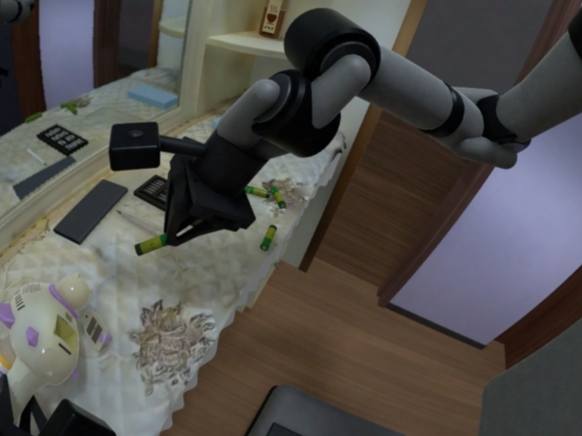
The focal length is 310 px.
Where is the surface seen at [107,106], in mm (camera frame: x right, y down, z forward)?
(-326, -201, 458)

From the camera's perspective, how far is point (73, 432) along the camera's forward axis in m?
0.120

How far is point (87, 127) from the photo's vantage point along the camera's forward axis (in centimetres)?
43.4

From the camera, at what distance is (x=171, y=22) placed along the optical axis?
0.493 metres

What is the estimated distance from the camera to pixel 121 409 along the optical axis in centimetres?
25.8

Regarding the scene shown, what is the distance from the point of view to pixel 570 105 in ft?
0.688

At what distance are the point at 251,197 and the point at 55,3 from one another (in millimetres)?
470

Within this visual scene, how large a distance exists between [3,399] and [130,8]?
55.1cm

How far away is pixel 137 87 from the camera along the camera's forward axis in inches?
20.00

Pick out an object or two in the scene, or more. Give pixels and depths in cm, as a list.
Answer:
- battery cover (91,325): 30.3 cm
- black screwdriver bit case (141,195): 48.9 cm
- brown bottle (277,1): 64.6 cm

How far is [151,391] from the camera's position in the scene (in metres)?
0.285

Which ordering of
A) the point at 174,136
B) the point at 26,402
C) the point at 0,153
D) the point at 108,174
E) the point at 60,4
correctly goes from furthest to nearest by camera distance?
the point at 174,136 > the point at 108,174 > the point at 0,153 > the point at 60,4 > the point at 26,402

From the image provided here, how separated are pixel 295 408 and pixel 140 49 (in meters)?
0.930

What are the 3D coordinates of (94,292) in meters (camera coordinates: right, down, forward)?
(-0.266, 0.099, 0.349)

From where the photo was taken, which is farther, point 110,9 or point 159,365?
point 110,9

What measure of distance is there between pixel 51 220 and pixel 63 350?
0.301 meters

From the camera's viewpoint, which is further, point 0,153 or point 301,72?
point 0,153

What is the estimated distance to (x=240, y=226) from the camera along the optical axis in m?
0.279
